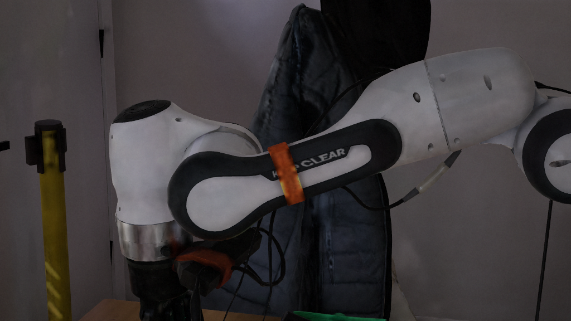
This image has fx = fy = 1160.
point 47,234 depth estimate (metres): 3.05
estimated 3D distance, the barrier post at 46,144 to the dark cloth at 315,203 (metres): 1.03
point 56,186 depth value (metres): 3.02
